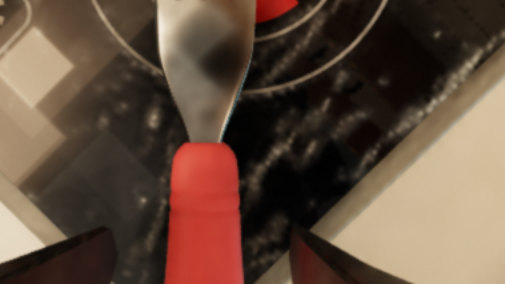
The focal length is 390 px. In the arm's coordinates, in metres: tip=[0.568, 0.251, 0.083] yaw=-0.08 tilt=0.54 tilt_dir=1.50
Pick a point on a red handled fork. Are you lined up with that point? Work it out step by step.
Red handled fork: pixel (197, 92)
Spot straight below the gripper: (205, 227)
Error right in the picture ≈ -0.001 m
Error up in the picture ≈ 0.039 m
Picture right, in the arm's axes = (cos(yaw), sin(yaw)) = (cos(-0.08), sin(-0.08)) = (0.997, -0.080)
Picture up, in the arm's axes = (-sin(yaw), cos(yaw)) = (0.080, 0.997)
Move = error right · picture right + error up · picture up = -0.001 · (0.997, -0.080) + 0.039 · (0.080, 0.997) = (0.002, 0.039) m
New position = tip + move = (0.568, 0.251) + (0.002, 0.039) = (0.570, 0.290) m
Length of the move = √(0.002² + 0.039²) = 0.039 m
Lined up (within 0.02 m)? 0.039 ≥ 0.02, so no
